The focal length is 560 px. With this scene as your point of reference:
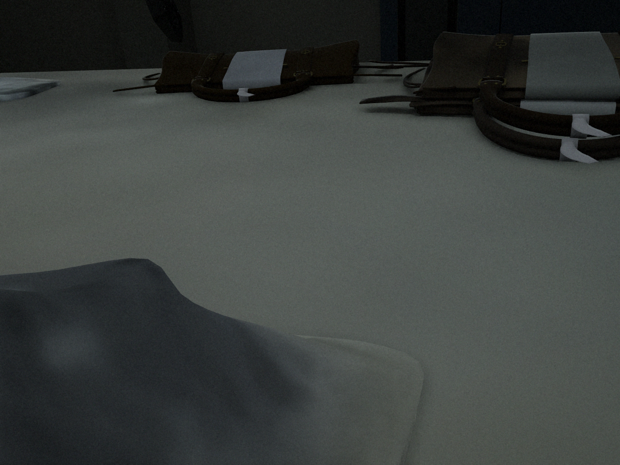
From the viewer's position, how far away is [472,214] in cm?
51.0

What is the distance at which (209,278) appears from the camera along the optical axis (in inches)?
17.26

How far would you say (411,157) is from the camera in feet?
2.177

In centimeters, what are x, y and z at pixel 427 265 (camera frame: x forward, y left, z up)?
(43.2, -9.0, -2.5)

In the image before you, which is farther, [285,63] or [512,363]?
[285,63]

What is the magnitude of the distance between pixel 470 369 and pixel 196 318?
0.158 m

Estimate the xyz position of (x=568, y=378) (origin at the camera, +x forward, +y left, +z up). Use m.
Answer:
(0.310, -0.142, -0.080)

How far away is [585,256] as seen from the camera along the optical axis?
1.401 feet

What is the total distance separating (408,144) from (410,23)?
2.753 feet

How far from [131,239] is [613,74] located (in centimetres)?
65.8

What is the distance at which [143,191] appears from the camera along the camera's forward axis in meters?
0.625

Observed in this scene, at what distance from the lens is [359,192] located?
1.896 ft

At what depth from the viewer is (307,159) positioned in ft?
2.252

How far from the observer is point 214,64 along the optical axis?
3.898 feet

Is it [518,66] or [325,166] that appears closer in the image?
[325,166]

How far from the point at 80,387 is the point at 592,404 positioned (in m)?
0.247

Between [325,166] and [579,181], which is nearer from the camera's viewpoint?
[579,181]
